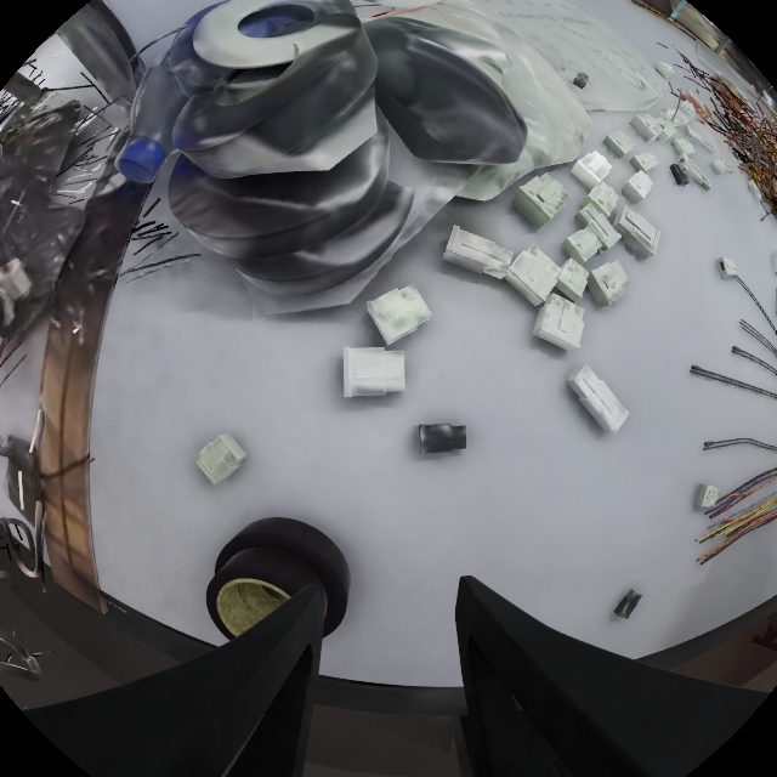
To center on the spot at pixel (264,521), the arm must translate left.
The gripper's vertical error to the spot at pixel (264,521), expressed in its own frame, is 1.6 cm down.
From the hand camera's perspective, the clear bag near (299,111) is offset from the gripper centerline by 13.4 cm up.
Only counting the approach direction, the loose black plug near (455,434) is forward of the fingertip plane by 6.9 cm.
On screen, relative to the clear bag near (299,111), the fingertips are lower.
